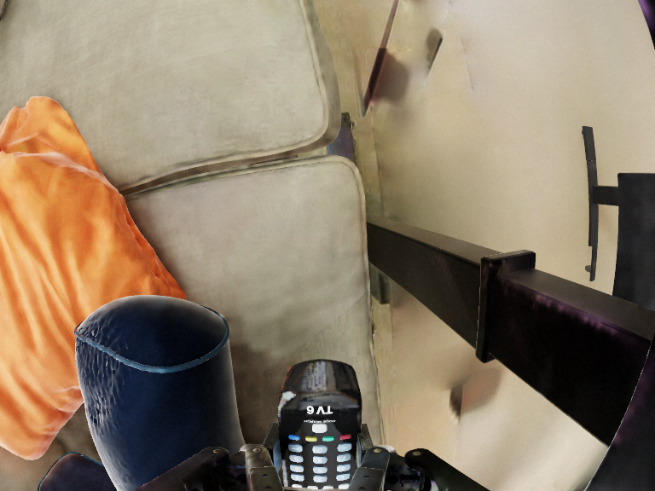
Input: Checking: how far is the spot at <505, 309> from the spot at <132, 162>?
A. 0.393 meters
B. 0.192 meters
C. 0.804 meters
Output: A.
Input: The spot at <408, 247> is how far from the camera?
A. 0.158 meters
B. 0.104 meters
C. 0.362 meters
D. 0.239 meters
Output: C.
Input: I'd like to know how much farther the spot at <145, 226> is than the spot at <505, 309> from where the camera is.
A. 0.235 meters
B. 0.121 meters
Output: B.
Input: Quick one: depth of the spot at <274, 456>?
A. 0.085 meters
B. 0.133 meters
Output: B.
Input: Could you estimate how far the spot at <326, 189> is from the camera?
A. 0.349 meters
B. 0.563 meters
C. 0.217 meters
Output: A.
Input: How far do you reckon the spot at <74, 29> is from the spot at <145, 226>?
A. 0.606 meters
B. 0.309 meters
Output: B.
